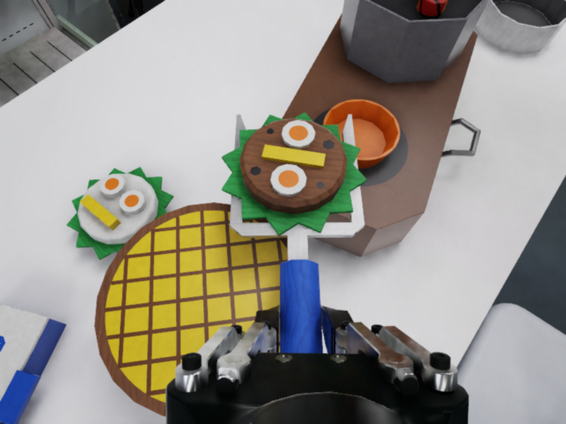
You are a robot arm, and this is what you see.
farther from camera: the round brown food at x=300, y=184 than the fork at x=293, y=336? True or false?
True
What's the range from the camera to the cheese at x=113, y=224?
Somewhere near 0.355 m.
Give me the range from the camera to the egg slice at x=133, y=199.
That's 0.366 m.
